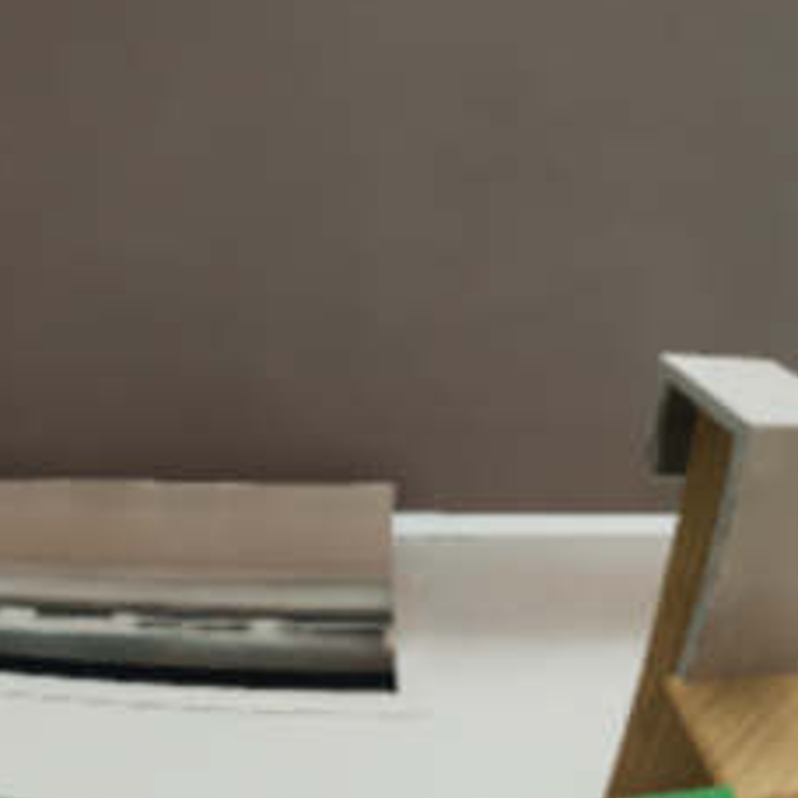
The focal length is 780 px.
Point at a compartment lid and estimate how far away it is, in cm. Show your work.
Position in the image: (257, 547)
Endpoints: (93, 611), (94, 483)
Apparent size = sqrt((94 - 93)**2 + (611 - 483)**2) = 128 px
Actual size ~ 7.0 cm
Distance from the camera = focal length * actual size / apparent size = 780 * 7.0 / 128 = 42.7 cm
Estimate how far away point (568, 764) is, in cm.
28.5
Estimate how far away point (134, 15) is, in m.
0.326
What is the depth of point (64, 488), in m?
0.405
